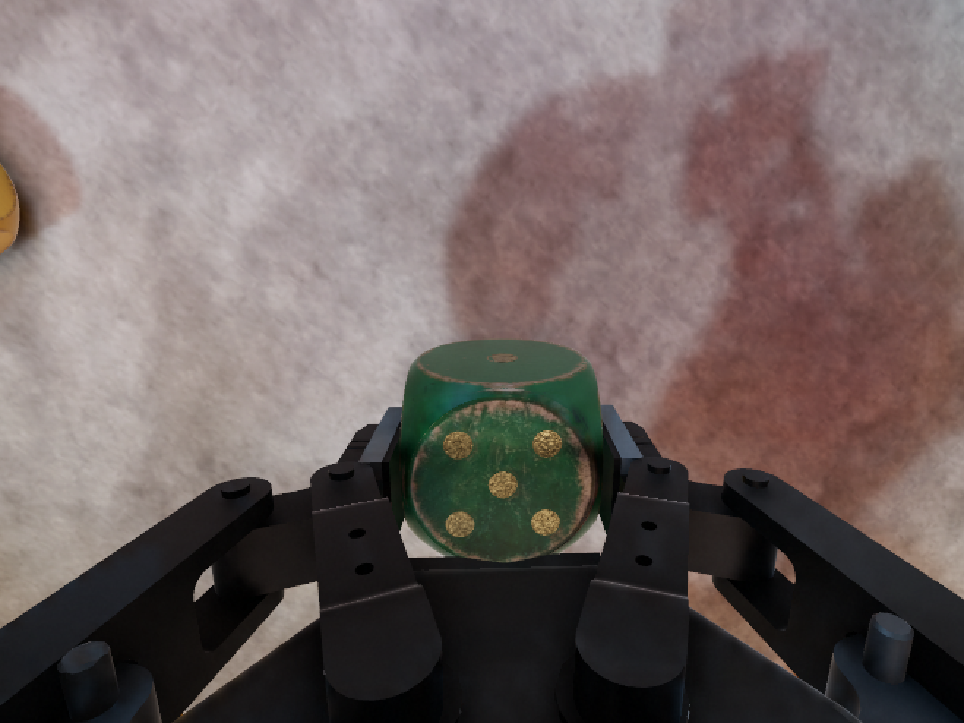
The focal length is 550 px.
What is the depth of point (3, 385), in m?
0.215
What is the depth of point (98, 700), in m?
0.066
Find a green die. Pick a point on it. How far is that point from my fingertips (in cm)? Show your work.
Where the fingertips would meet: pixel (501, 443), depth: about 15.5 cm
Green die: pixel (477, 403), depth: about 12.6 cm
Ahead = object depth - fingertip depth = 12.6 - 15.5 = -2.9 cm
Right of the fingertips: about -0.4 cm
Down from the fingertips: about -1.4 cm
Straight-line distance = sqrt(ahead^2 + right^2 + down^2) = sqrt((-2.9)^2 + (-0.4)^2 + (-1.4)^2) = 3.2 cm
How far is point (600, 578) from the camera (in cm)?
7.3
